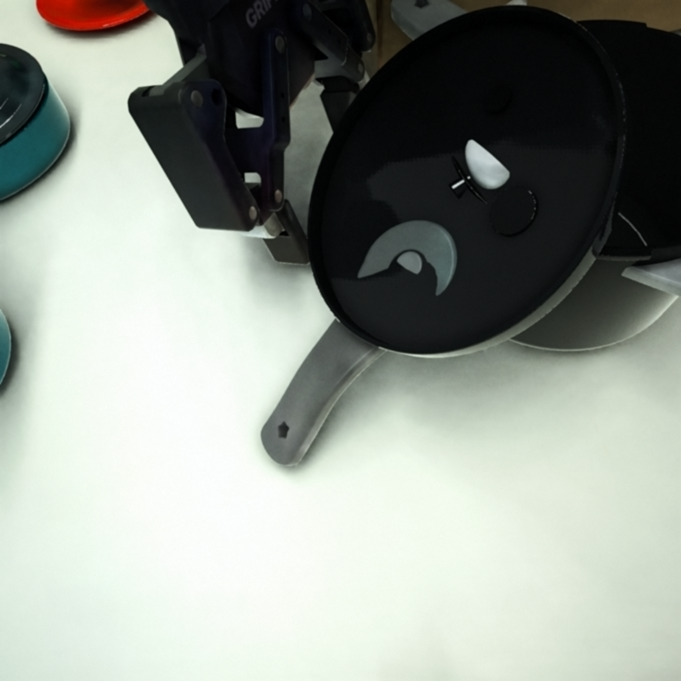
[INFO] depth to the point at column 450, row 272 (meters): 0.191
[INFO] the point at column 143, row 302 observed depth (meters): 0.277
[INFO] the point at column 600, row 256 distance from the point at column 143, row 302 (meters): 0.208
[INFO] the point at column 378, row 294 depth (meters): 0.208
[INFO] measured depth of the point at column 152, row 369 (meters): 0.259
